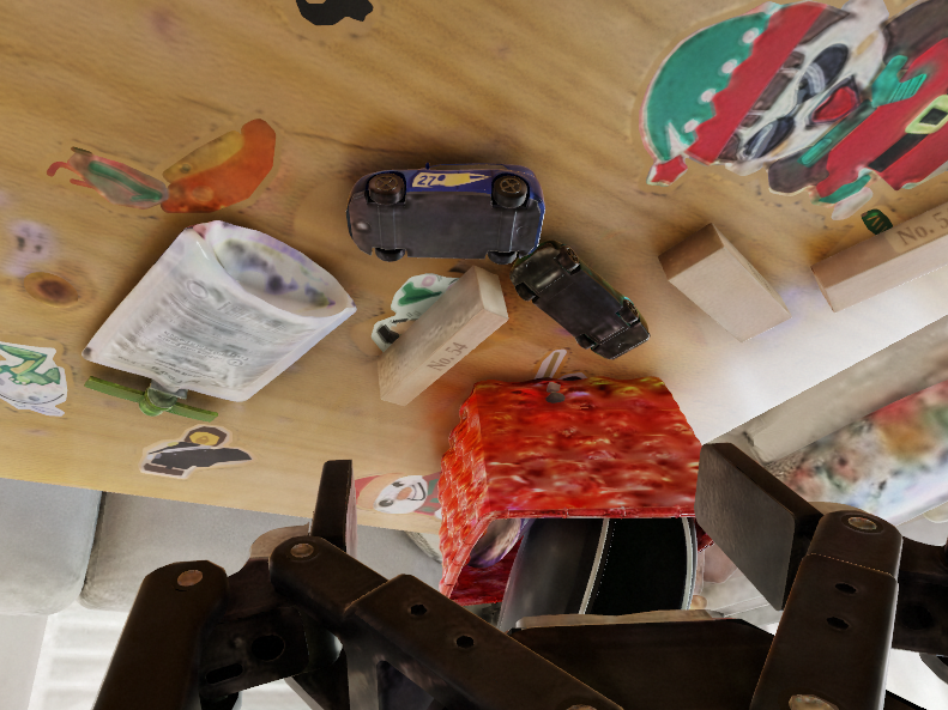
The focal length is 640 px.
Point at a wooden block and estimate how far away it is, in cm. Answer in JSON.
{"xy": [468, 296], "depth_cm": 26.8}
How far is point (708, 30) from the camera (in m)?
0.196
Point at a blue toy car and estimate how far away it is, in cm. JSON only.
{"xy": [452, 199], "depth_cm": 21.1}
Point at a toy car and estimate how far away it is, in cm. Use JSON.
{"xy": [575, 291], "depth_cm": 26.8}
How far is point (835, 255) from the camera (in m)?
0.287
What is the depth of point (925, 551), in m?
0.115
